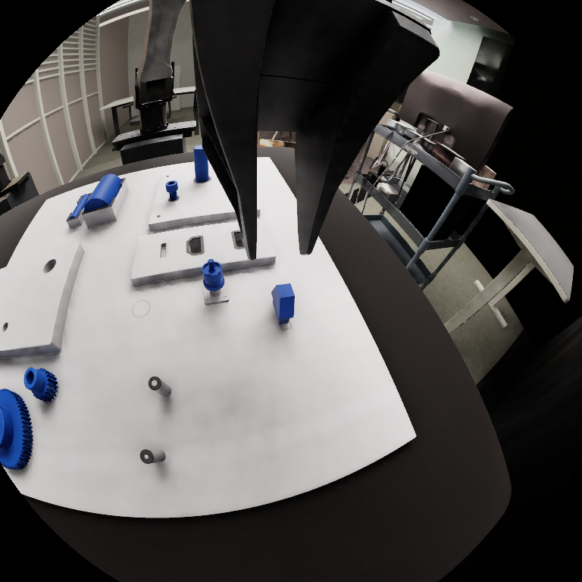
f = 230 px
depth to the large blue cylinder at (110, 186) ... 7.2 inches
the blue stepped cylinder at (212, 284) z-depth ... 5.7 inches
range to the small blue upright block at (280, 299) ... 5.4 inches
